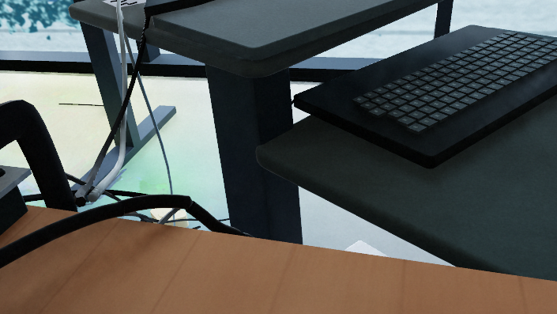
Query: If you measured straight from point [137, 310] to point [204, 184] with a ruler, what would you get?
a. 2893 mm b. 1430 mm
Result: b.
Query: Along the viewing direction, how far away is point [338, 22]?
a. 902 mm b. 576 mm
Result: b.
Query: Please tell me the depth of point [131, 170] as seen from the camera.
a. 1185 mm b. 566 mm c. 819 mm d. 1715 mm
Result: d.
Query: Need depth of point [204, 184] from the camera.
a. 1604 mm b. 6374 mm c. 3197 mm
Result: a.
